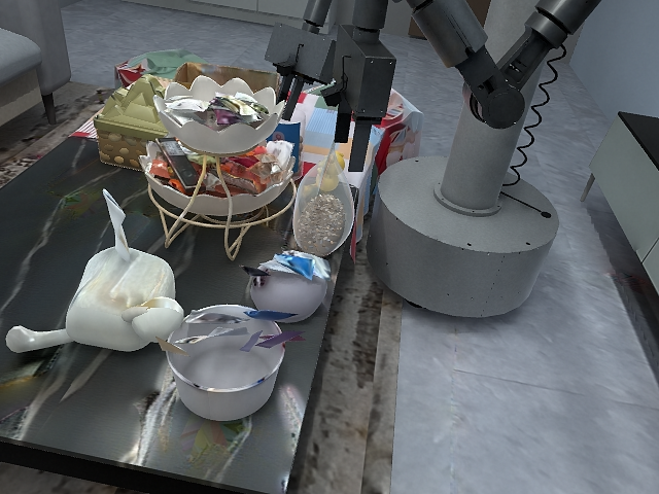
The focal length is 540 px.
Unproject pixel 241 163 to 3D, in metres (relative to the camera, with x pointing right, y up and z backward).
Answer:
(-0.176, 0.168, -1.079)

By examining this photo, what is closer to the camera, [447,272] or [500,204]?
[447,272]

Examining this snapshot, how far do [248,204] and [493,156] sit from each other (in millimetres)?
706

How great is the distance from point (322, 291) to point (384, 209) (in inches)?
24.09

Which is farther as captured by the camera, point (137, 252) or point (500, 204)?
point (500, 204)

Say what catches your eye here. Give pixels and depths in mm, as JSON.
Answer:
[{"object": "cream wire tier stand", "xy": [230, 209], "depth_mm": 902}, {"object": "white scalloped bowl", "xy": [192, 133], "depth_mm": 786}, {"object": "white upright strip", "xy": [119, 245], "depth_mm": 778}, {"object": "white rounded container", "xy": [127, 322], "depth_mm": 720}, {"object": "pale purple sachet", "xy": [251, 342], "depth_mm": 685}]

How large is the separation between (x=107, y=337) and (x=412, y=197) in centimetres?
96.3

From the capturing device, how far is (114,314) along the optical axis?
71.5cm

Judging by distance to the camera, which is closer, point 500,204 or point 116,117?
point 116,117

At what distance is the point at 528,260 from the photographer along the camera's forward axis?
1.38 m

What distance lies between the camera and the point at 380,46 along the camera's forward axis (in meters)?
0.76

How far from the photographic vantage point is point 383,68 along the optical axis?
72.2cm

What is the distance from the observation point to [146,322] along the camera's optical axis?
0.70m

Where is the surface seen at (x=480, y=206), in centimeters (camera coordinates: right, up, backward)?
(40.4, 10.9, -144.7)

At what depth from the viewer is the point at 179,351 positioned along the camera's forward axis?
0.68 metres

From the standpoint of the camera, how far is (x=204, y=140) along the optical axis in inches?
31.27

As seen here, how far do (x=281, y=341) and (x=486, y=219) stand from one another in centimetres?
90.2

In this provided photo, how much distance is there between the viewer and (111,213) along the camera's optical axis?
0.73 m
